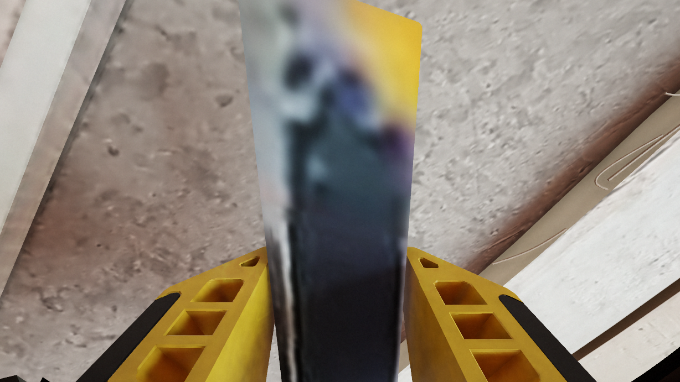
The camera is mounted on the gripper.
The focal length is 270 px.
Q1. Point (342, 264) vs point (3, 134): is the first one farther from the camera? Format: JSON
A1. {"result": false}

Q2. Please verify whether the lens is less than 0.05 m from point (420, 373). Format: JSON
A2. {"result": false}

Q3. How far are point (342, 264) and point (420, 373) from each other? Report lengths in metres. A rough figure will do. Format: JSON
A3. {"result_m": 0.04}

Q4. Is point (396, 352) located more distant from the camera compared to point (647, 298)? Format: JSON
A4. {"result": false}

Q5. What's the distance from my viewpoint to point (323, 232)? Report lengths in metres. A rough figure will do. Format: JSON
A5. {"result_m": 0.09}

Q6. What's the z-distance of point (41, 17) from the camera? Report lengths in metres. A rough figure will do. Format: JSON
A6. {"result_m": 0.11}

